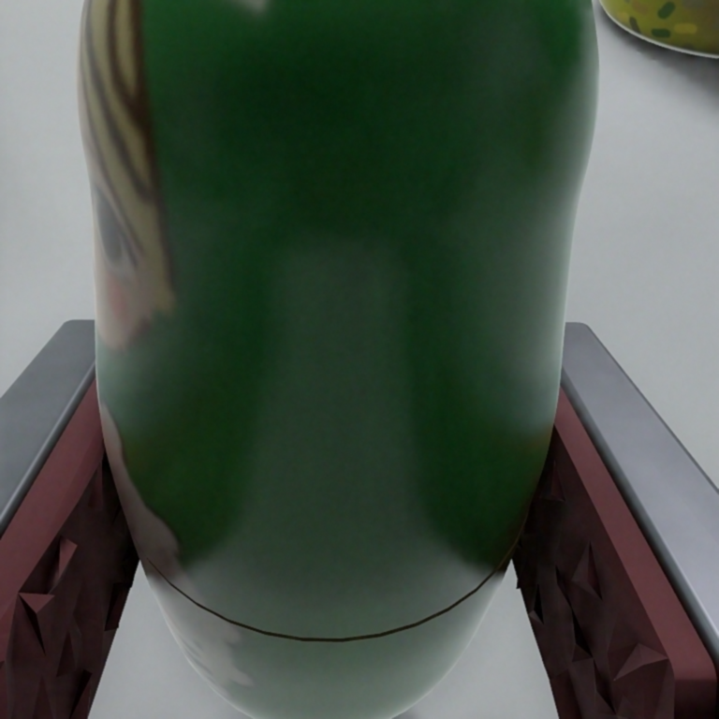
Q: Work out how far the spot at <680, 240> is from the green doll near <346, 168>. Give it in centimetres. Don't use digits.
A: Fifteen centimetres.
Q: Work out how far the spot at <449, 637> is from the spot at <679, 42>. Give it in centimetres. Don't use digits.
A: Twenty-one centimetres.
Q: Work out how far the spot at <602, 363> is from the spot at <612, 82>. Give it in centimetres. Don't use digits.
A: Seventeen centimetres.
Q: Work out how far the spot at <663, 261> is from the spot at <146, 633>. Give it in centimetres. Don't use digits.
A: Twelve centimetres.
